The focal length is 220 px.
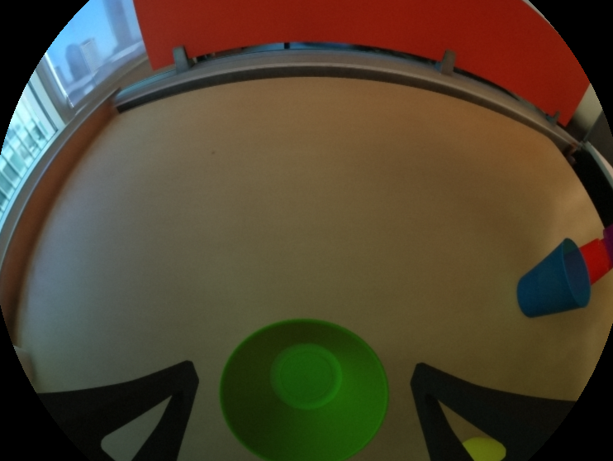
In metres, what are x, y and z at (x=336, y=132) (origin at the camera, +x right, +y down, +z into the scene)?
(0.043, -0.142, 0.293)

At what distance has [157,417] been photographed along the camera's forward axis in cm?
11.5

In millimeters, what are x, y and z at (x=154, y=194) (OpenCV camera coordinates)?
(-203, -49, 242)

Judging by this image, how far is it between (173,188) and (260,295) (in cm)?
18.6

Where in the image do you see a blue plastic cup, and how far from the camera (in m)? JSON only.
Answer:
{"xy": [545, 295], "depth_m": 0.116}

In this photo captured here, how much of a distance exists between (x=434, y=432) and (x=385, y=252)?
16.3 centimetres

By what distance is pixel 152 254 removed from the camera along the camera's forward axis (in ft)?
0.652

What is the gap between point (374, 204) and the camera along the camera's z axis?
0.228 m

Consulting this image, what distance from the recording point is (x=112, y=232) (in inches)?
8.41

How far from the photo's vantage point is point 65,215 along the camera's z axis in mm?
233

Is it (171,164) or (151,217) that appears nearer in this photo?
(151,217)

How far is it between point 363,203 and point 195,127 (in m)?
0.308

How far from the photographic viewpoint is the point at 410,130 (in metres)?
0.304

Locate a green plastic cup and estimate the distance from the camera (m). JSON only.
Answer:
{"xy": [341, 381], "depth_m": 0.138}

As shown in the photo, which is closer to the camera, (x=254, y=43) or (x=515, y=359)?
(x=515, y=359)

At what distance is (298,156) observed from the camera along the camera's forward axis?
266mm

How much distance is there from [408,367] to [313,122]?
33.3 cm

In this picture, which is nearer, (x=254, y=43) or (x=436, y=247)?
(x=436, y=247)

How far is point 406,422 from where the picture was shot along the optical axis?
11.9cm
